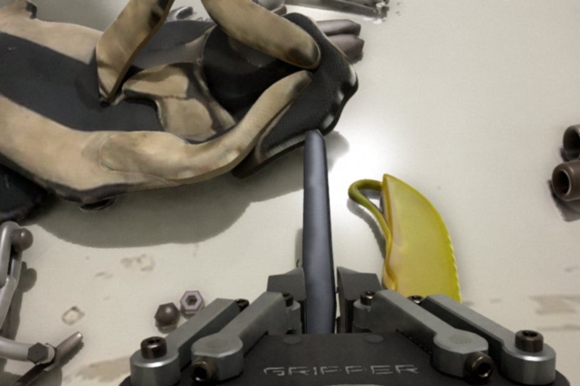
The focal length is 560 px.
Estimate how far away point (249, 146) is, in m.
0.274
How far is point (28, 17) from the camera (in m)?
0.317
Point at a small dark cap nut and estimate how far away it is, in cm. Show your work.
Location: (165, 319)
Edge pixels: (159, 304), (176, 325)
Apparent size = sqrt((176 - 159)^2 + (325 - 304)^2) = 27 px
Physical size: about 1.3 cm
Depth = focal length * physical size / apparent size = 560 * 1.3 / 27 = 27.0 cm
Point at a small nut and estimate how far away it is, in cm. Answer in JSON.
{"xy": [194, 295], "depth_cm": 26.7}
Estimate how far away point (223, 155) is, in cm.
26.5
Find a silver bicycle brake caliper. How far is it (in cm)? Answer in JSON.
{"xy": [0, 247], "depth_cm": 25.6}
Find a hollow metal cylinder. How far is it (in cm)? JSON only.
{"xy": [575, 185], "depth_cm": 27.2}
